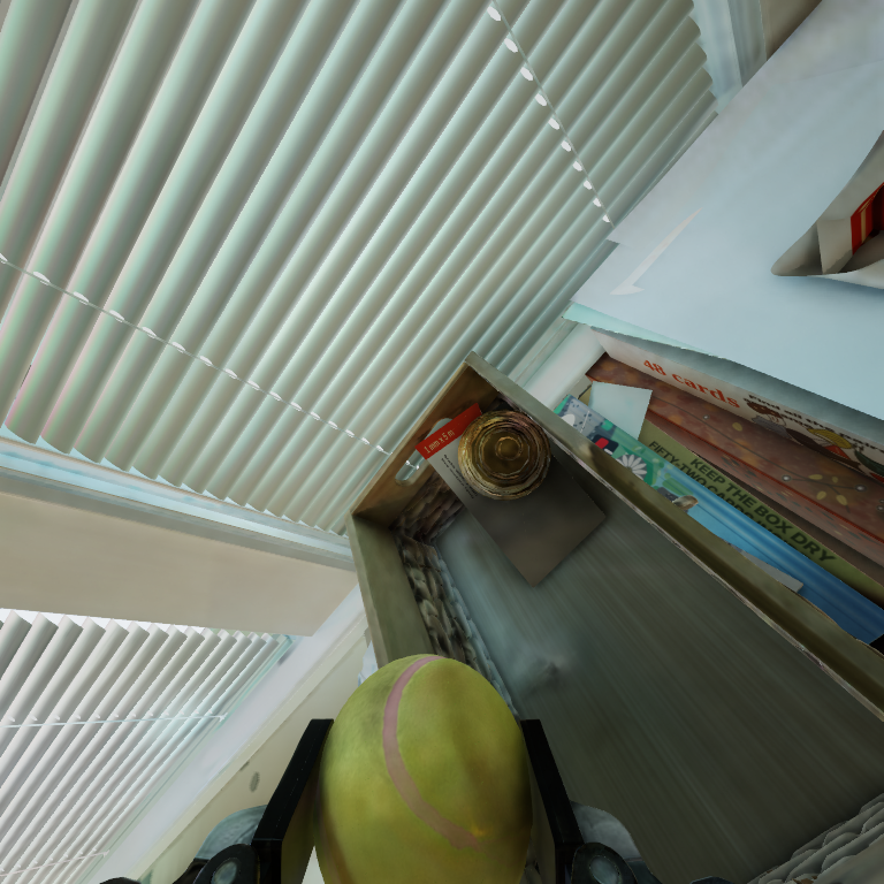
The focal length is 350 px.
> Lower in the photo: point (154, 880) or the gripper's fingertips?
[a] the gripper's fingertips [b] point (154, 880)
[b] point (154, 880)
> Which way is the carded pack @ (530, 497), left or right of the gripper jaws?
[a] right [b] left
[a] right
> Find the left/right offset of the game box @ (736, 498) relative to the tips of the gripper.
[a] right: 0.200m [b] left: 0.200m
[a] right: 0.200m
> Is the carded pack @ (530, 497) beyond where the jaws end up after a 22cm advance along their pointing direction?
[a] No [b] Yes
[a] No
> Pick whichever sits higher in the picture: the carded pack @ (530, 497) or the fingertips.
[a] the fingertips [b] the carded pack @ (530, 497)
[b] the carded pack @ (530, 497)
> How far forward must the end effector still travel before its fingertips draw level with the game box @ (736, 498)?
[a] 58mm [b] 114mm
[b] 114mm
